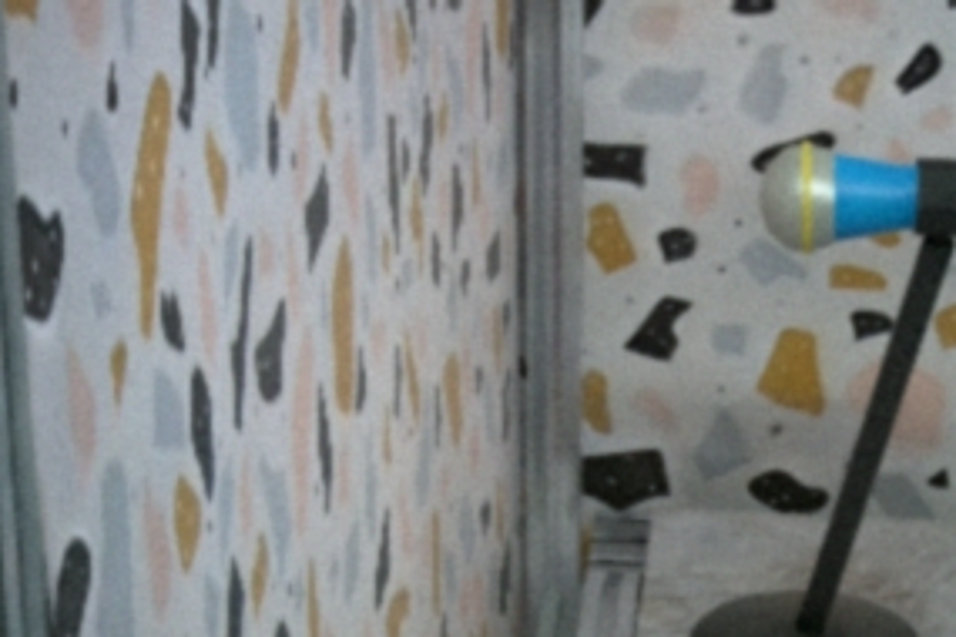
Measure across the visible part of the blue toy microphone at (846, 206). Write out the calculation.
Actual span ≈ 7.1 cm
Edges: (760, 187), (914, 221)
Apparent span = √((914 − 760)² + (221 − 187)²) = 158 px
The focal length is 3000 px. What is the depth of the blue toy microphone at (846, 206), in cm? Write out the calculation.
Depth = focal length × actual span / apparent span = 3000 × 7.1 / 158 = 134.8 cm
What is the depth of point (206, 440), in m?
0.837
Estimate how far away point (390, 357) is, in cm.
123.4
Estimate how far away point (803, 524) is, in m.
1.691
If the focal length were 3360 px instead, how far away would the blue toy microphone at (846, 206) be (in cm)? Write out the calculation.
Depth = focal length × actual span / apparent span = 3360 × 7.1 / 158 = 151.0 cm
